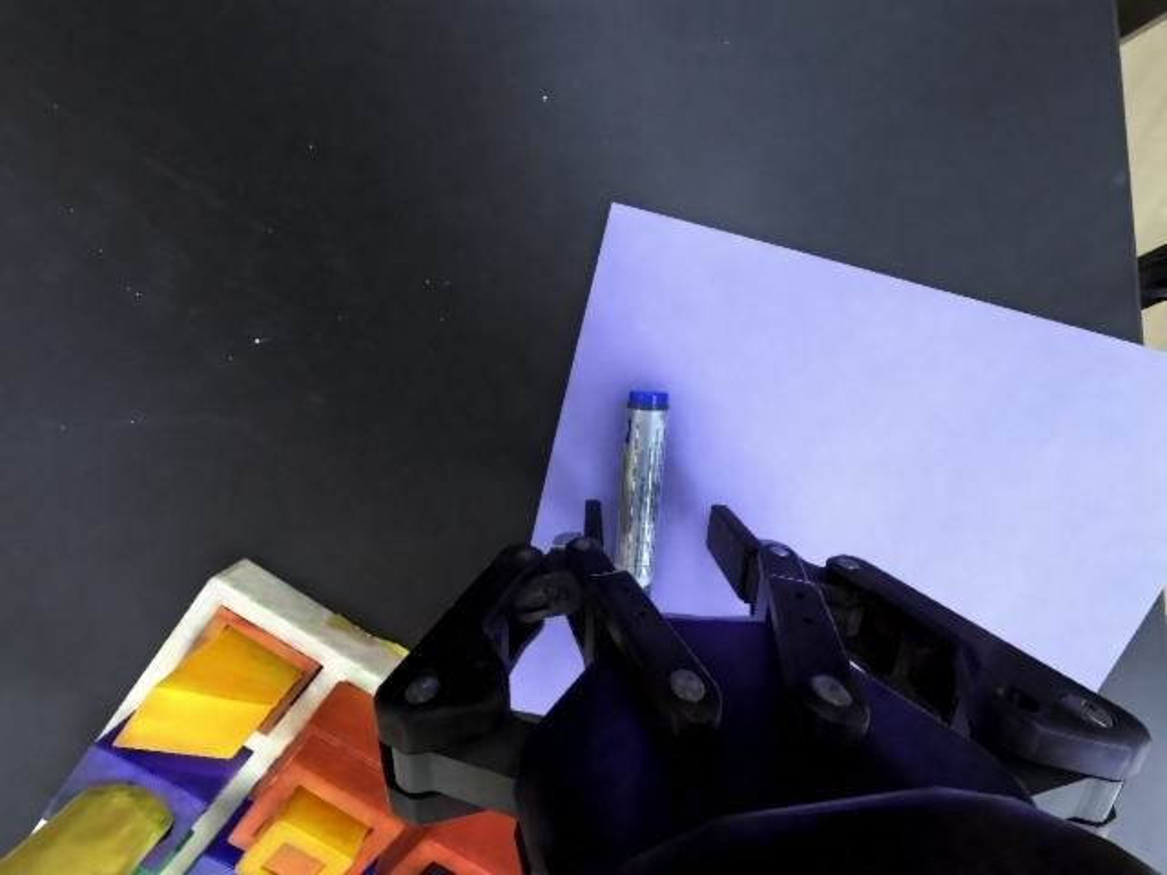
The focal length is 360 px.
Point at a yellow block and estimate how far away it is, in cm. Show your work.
Location: (230, 702)
Endpoints: (168, 674), (247, 739)
Size in the image = √((247 − 168)² + (739 − 674)²) = 102 px
True size ≈ 4.6 cm
Depth = focal length × true size ÷ size in the image = 360 × 4.6 ÷ 102 = 16.2 cm
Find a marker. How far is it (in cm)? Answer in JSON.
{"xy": [631, 514], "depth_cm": 15.6}
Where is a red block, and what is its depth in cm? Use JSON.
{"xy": [363, 786], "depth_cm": 15.1}
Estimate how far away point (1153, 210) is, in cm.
81.1
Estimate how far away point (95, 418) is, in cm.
16.4
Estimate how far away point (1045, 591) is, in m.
0.187
